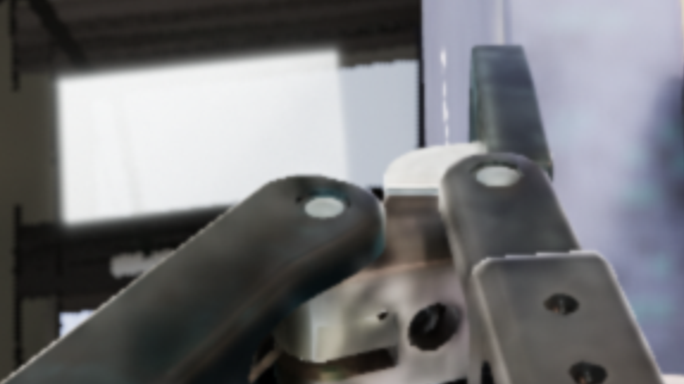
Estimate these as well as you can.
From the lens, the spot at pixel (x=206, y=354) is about 10.2 centimetres away.
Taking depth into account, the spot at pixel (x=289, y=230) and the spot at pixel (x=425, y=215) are 1.9 centimetres apart.
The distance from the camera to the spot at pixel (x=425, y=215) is 12.9 centimetres.
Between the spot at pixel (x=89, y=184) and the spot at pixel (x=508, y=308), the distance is 41.6 centimetres.
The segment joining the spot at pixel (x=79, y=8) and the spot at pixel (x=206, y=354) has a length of 43.6 centimetres.
